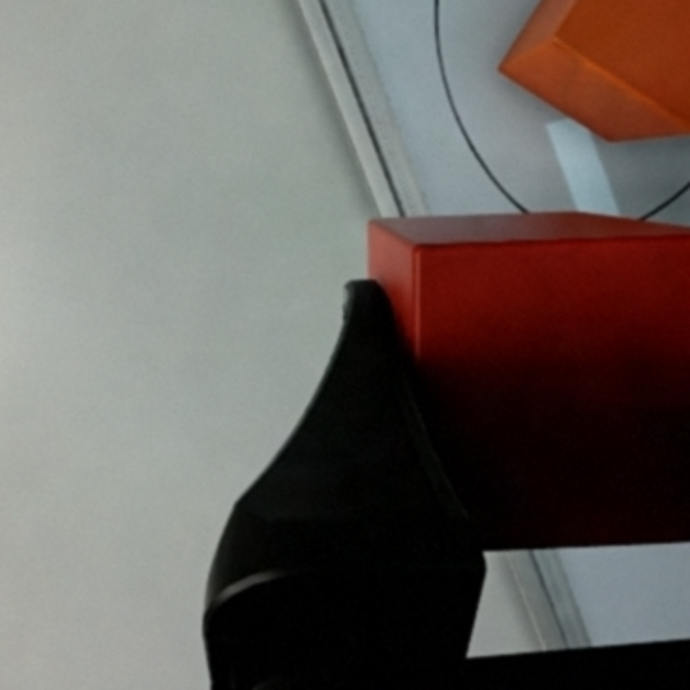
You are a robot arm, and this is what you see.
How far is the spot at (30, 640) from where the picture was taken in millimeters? 270
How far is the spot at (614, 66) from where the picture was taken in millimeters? 159
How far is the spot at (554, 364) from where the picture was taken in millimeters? 96
